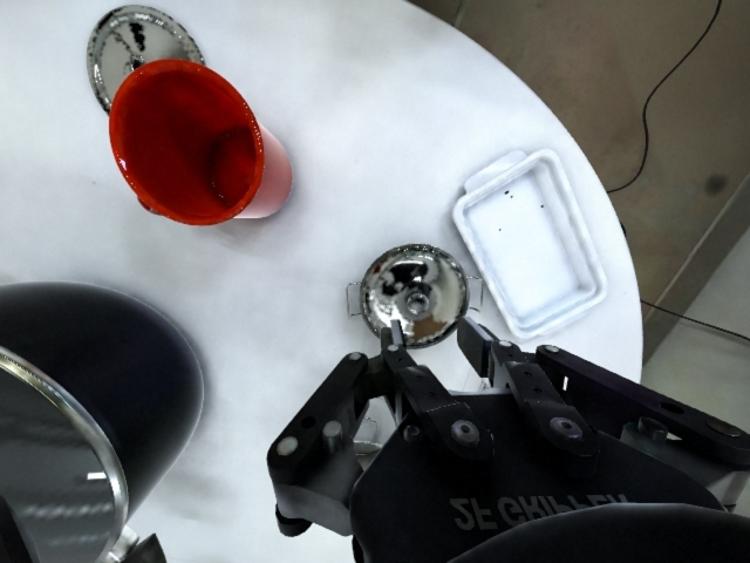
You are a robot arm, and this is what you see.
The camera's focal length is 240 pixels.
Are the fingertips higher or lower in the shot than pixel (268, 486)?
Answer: Higher.
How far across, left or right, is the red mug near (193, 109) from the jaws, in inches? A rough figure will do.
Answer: Left: 7 inches.
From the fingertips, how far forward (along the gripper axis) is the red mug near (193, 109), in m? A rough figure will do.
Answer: 0.05 meters.
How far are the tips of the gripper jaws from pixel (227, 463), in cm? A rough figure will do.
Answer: 33 centimeters.
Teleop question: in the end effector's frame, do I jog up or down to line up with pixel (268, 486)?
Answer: Down.
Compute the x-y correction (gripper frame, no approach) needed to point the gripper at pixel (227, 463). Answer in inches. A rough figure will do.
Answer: Left: 9 inches; down: 9 inches.
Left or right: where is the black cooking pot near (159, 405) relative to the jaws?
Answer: Left.
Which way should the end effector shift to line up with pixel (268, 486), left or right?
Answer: Left.
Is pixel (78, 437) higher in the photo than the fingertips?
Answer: No.
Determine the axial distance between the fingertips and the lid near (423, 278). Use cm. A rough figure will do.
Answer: 5 centimeters.
